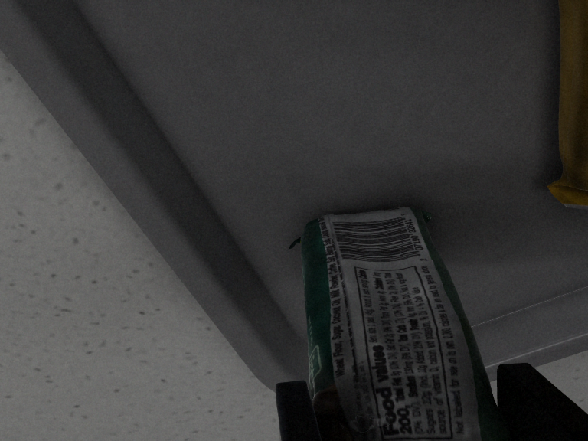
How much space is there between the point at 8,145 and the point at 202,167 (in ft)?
0.21

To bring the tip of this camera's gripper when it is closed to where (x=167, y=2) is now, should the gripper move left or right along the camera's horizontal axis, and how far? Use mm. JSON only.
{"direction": "left", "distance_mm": 61}

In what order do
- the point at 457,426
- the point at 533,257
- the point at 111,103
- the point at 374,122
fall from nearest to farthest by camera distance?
the point at 457,426
the point at 111,103
the point at 374,122
the point at 533,257

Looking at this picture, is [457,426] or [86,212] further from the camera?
[86,212]

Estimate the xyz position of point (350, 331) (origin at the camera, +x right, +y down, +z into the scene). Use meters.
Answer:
(0.014, 0.028, 0.180)

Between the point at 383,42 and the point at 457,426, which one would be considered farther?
the point at 383,42

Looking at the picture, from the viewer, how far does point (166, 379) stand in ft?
1.02

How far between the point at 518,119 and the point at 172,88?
0.11 m

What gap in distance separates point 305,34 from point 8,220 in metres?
0.12

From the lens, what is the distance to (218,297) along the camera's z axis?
253mm

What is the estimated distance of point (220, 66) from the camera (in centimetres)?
21.4

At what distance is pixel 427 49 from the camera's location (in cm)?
21.8

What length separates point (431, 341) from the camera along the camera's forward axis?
0.572 ft

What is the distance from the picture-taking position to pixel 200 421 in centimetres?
33.3

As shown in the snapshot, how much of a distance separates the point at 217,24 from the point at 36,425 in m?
0.21

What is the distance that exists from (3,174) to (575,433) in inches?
7.41

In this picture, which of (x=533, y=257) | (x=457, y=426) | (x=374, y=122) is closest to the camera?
(x=457, y=426)

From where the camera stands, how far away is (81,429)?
0.33 metres

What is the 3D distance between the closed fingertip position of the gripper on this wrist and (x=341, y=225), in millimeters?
85

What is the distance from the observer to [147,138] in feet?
0.72

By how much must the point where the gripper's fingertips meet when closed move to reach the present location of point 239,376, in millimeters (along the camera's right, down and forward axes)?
(-49, 25, 148)

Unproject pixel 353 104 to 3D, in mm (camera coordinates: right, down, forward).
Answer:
(19, -37, 227)

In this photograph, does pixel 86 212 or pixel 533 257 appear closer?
pixel 86 212

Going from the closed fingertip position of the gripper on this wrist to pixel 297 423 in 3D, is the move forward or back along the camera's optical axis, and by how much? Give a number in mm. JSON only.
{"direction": "back", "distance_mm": 28}

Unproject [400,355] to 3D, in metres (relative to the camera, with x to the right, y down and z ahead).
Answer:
(0.025, 0.032, 0.171)

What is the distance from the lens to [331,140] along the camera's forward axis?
23.5 cm

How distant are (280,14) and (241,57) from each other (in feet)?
0.06
